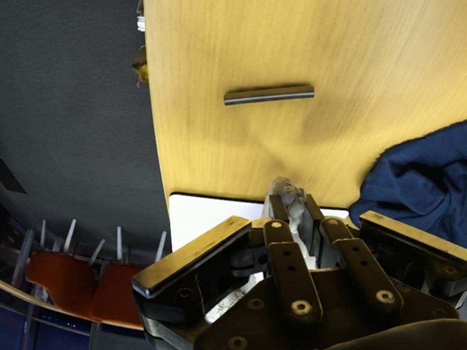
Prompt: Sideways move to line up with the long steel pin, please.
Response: 0.3cm to the right

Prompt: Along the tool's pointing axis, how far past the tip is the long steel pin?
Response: 2.2cm

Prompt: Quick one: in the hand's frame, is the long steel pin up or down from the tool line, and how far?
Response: 6.8cm up

